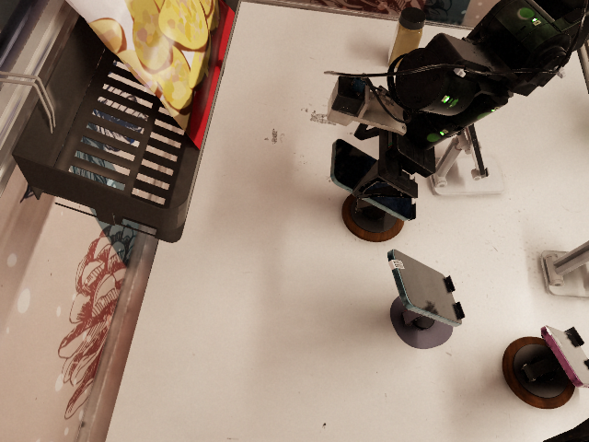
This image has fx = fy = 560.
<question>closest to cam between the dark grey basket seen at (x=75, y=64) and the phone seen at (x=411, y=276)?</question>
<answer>dark grey basket</answer>
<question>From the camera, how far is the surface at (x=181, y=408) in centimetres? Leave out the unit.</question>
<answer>67.6</answer>
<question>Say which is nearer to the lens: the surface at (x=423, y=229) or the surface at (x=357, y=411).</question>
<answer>surface at (x=357, y=411)</answer>
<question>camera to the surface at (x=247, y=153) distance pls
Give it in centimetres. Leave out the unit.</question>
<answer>89.1</answer>
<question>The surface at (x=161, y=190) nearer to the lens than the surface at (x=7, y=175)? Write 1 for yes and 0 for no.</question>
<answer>0</answer>
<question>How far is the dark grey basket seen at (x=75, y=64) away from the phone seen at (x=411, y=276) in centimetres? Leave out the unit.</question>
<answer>40.7</answer>
